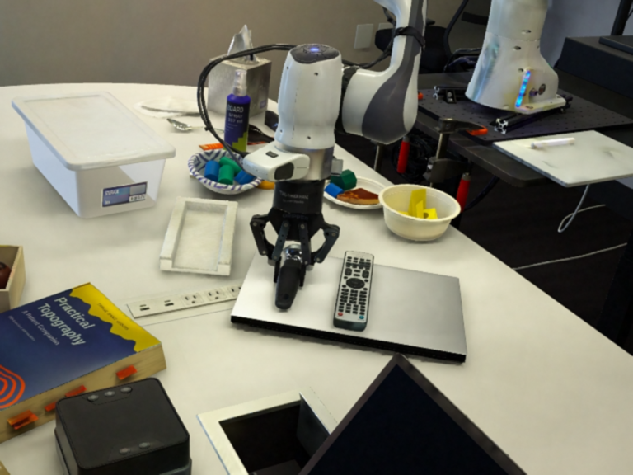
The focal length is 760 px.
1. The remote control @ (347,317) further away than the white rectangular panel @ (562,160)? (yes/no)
no
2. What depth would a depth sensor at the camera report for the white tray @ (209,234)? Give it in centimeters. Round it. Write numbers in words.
one hundred thirty-three centimetres
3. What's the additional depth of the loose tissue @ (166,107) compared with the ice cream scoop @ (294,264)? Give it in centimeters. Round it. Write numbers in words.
sixty-eight centimetres
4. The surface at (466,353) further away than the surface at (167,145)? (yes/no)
no
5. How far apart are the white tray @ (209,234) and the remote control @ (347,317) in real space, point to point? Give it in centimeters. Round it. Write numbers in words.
thirty-five centimetres
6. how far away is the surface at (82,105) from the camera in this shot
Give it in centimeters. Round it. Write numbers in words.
one hundred fifty centimetres
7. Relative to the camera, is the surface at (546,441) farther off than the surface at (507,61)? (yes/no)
no
